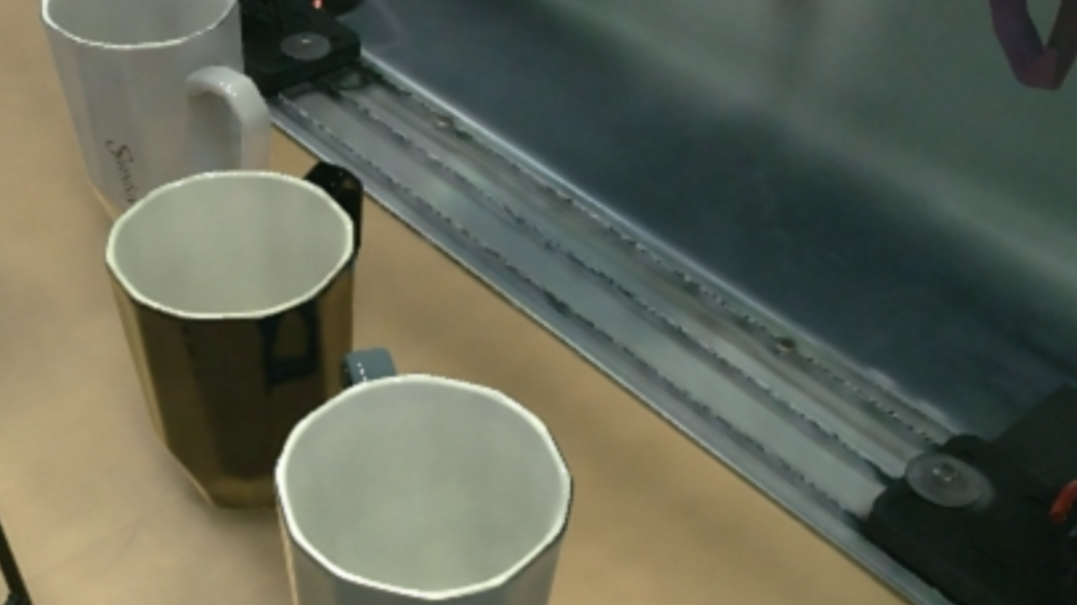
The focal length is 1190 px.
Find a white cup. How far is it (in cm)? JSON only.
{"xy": [123, 35], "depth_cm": 56.6}
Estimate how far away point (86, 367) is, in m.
0.525
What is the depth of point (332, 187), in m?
0.446
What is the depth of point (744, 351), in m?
0.547
